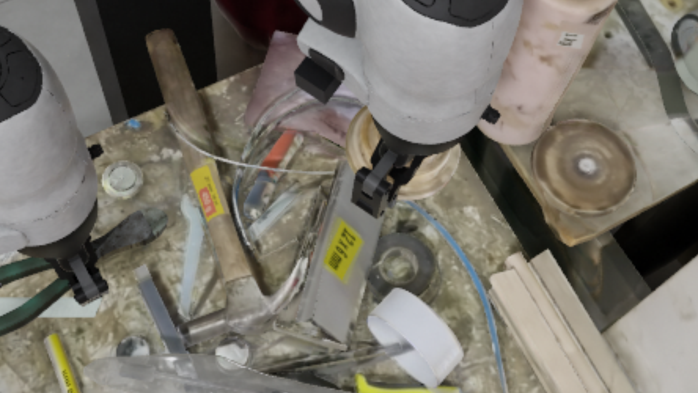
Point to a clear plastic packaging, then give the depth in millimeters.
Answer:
(197, 392), 850 millimeters

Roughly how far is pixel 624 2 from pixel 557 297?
316mm

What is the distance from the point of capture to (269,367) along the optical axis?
0.903m

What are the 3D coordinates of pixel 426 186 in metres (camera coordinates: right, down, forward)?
(0.064, -0.008, 0.810)

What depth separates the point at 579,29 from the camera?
0.731 meters

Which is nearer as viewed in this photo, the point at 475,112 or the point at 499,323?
the point at 475,112

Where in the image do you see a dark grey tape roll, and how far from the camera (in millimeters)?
(379, 283), 927 millimeters

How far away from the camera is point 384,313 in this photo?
0.860 m

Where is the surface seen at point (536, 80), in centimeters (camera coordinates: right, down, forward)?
(15.3, -9.4, 80.6)

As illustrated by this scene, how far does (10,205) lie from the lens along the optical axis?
635mm

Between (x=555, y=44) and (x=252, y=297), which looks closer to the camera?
(x=555, y=44)

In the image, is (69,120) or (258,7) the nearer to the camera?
(69,120)

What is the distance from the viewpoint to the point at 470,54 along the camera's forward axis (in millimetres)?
514

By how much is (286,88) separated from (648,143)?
1.164ft

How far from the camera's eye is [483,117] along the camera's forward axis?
63.8 cm

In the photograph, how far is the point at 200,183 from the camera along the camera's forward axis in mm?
938

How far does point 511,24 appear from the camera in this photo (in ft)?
1.698

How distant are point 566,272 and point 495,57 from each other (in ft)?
1.703

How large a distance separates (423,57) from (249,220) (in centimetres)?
47.4
